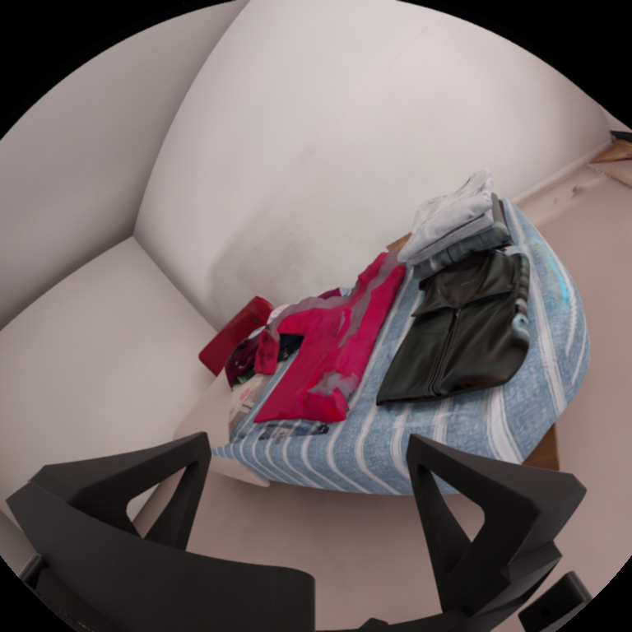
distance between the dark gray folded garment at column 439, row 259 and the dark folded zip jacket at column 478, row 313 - 0.22 m
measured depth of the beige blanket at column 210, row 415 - 1.15 m
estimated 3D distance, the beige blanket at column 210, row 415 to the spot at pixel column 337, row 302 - 0.78 m
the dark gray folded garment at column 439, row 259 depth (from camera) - 0.58 m
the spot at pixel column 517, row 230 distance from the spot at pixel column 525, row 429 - 0.48 m
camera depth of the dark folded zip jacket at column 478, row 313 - 0.40 m
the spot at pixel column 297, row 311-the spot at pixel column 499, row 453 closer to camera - the spot at pixel column 499, row 453
